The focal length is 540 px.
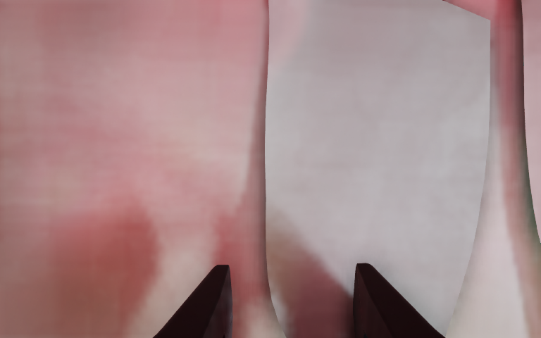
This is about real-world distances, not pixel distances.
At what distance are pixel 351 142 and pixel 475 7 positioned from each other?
5.9cm

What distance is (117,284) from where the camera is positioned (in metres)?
0.147

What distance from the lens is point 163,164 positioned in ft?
0.502

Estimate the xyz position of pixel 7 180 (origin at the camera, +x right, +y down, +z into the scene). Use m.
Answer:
(-0.076, 0.003, 0.154)

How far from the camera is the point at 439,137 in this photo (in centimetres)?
14.2

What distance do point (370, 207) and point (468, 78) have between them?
0.152 ft

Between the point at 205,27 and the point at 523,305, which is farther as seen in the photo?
the point at 205,27

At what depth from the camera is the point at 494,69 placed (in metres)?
0.155

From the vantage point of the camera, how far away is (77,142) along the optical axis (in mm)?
156

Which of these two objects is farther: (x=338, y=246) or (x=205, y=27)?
(x=205, y=27)

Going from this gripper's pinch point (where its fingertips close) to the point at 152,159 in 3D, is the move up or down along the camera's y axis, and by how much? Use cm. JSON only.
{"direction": "up", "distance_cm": 2.8}

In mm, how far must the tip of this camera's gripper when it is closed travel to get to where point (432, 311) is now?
32

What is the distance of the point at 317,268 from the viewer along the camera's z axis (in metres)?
0.128

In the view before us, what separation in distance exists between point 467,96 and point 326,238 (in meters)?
0.055

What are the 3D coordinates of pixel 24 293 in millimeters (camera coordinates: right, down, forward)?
(-68, 34, 148)

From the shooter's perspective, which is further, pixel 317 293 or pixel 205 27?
pixel 205 27

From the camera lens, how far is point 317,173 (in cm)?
14.1

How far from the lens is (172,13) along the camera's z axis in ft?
0.535

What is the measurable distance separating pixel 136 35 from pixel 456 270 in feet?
0.366

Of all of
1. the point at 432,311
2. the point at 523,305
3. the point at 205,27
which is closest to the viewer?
the point at 432,311

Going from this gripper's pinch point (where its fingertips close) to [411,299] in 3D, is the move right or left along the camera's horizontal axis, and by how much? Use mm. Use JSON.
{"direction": "right", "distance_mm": 27}

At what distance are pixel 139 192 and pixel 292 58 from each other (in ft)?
0.192

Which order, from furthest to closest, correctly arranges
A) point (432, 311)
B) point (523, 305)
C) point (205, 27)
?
1. point (205, 27)
2. point (523, 305)
3. point (432, 311)

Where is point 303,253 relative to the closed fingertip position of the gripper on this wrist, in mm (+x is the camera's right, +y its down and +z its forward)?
(3, -5, 13)

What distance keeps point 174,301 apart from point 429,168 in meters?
0.076

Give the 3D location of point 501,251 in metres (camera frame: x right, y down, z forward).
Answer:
(0.062, 0.022, 0.144)

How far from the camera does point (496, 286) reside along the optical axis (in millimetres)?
142
